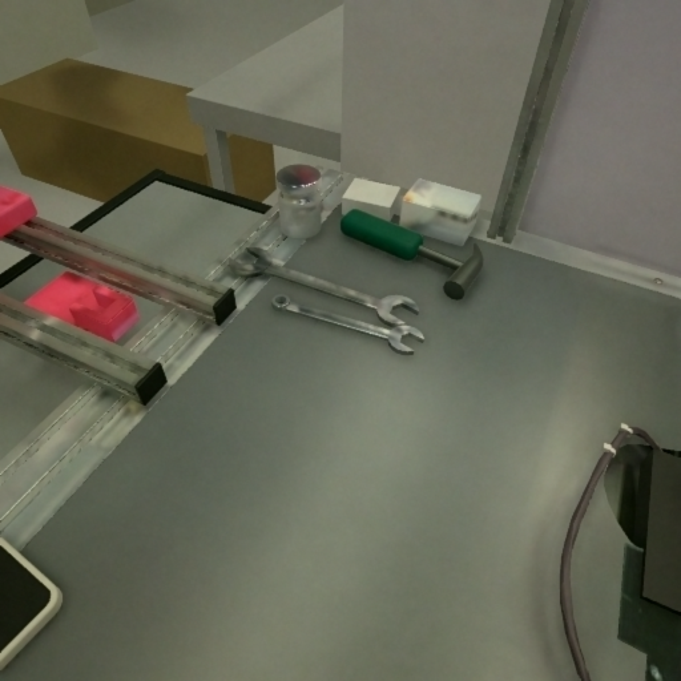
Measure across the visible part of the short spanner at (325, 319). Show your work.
Actual size ≈ 13.1 cm
Edge pixels: (272, 306), (401, 339)
Size in pixels = √((401 − 272)² + (339 − 306)²) = 133 px
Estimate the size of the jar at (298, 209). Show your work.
Actual size ≈ 8.2 cm
Edge pixels: (298, 163), (298, 239)
Size in pixels = 239 − 163 = 76 px
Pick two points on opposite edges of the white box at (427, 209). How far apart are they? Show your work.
Actual size ≈ 9.0 cm
Edge pixels: (401, 202), (475, 222)
Size in pixels = √((475 − 401)² + (222 − 202)²) = 77 px
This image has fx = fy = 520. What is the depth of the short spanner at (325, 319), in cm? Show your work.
Distance from the camera = focal length × actual size ÷ size in pixels = 520 × 13.1 ÷ 133 = 51.2 cm
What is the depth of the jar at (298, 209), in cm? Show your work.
Distance from the camera = focal length × actual size ÷ size in pixels = 520 × 8.2 ÷ 76 = 56.1 cm
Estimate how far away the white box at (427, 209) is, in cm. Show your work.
Distance from the camera = focal length × actual size ÷ size in pixels = 520 × 9.0 ÷ 77 = 60.8 cm
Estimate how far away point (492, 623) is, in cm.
33.6
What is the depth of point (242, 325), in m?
0.51
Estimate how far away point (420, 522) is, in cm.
38.0
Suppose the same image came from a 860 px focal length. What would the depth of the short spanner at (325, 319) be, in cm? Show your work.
Distance from the camera = focal length × actual size ÷ size in pixels = 860 × 13.1 ÷ 133 = 84.7 cm
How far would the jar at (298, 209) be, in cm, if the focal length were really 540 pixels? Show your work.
Distance from the camera = focal length × actual size ÷ size in pixels = 540 × 8.2 ÷ 76 = 58.3 cm
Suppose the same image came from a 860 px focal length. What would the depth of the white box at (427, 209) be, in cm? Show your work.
Distance from the camera = focal length × actual size ÷ size in pixels = 860 × 9.0 ÷ 77 = 100.5 cm
